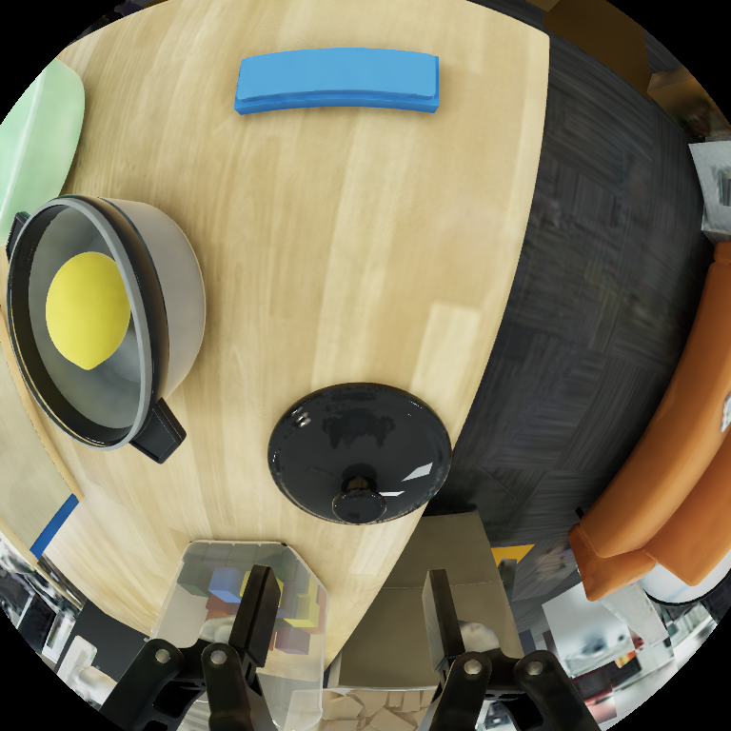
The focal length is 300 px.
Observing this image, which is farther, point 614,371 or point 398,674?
point 614,371

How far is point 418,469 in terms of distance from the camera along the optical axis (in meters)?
0.171

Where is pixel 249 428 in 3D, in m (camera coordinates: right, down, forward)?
(-0.072, 0.039, 0.175)

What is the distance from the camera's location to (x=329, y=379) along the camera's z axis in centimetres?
16.2

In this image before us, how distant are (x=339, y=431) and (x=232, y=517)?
0.467ft

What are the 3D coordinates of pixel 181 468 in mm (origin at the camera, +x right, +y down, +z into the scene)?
(-141, 79, 192)

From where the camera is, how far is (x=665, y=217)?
720 millimetres

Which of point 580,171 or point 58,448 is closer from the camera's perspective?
point 58,448

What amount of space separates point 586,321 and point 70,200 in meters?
1.286

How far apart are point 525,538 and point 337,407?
192.5cm

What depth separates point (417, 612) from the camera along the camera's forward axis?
0.618 meters

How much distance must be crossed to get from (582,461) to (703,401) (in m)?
0.703

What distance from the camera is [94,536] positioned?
0.265 metres

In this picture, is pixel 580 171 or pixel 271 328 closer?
pixel 271 328

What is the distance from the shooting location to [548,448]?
1.154 metres

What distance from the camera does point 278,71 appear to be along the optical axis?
86mm

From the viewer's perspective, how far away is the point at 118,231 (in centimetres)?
7.7
